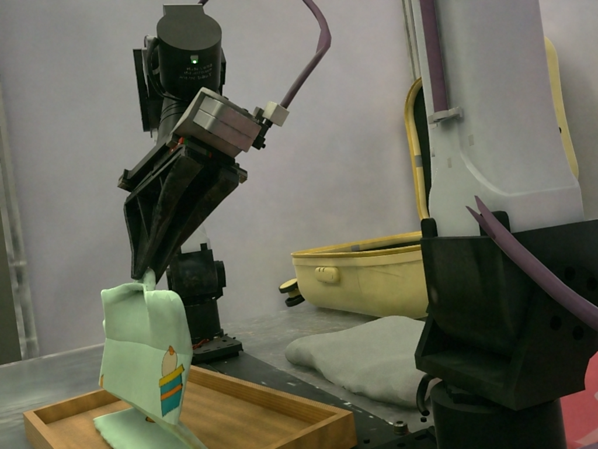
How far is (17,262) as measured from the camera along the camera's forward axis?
97.3 centimetres

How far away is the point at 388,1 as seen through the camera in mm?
1415

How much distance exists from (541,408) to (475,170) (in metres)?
0.114

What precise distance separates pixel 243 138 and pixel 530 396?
0.272 m

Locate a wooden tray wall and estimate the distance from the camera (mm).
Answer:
(267, 400), 472 mm

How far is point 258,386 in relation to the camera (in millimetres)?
491

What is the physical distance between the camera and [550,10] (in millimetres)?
1070

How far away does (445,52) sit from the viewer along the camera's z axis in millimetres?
252

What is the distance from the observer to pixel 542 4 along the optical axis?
3.555 feet

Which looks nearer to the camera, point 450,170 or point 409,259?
point 450,170

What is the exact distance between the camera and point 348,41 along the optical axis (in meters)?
1.353

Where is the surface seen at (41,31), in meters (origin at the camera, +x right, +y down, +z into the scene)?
(-0.525, -0.393, 1.036)

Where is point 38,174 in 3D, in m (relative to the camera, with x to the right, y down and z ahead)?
(-0.521, -0.100, 1.018)

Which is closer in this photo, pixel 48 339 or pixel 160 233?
pixel 160 233

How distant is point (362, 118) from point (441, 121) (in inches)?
44.26

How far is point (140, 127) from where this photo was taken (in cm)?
110.7

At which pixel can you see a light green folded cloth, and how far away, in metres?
[155,382], 0.386 metres

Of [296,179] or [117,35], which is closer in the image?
[117,35]

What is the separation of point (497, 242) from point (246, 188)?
1009mm
